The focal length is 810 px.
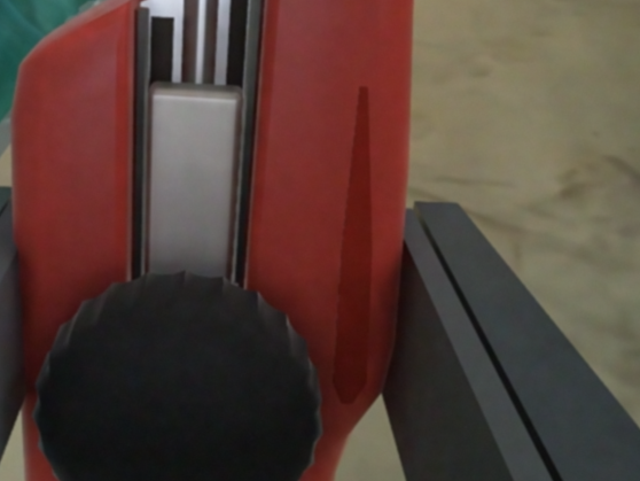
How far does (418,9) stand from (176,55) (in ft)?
1.971

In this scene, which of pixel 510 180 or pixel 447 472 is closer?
pixel 447 472

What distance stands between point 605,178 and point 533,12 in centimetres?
20.6

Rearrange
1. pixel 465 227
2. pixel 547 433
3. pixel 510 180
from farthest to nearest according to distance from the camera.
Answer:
pixel 510 180 → pixel 465 227 → pixel 547 433

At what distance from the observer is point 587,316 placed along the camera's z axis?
388mm

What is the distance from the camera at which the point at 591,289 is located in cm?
40.0

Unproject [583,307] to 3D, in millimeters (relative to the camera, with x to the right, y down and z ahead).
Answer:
(119, 30, 392)

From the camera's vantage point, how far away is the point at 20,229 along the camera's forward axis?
0.202 ft

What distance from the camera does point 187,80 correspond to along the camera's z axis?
6.2cm

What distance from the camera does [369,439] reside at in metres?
0.341

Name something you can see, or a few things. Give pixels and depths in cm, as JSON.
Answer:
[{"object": "red utility knife", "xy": [259, 79], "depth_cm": 5.8}]

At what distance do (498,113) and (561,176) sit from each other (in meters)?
0.070

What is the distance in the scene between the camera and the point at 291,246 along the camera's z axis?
6.2 cm

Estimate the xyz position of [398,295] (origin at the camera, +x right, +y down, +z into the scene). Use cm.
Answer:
(0.6, 0.4, 6.9)

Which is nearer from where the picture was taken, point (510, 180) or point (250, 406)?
point (250, 406)

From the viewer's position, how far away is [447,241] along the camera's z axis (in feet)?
0.229

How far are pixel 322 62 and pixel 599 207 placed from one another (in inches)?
16.33

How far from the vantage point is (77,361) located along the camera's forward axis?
0.187ft
